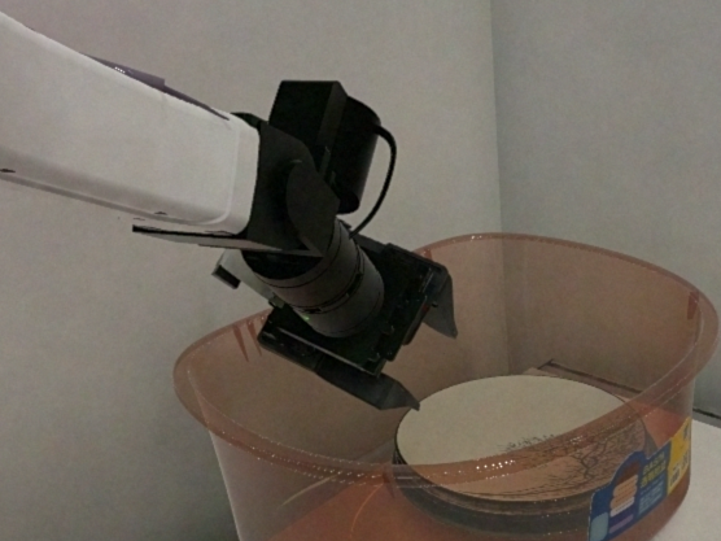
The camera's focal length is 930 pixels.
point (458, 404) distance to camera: 867mm.
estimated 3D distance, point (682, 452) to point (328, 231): 367mm.
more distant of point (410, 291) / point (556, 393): Point (556, 393).
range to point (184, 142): 402mm.
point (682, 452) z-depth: 697mm.
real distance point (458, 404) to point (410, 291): 283mm.
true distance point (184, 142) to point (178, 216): 32mm.
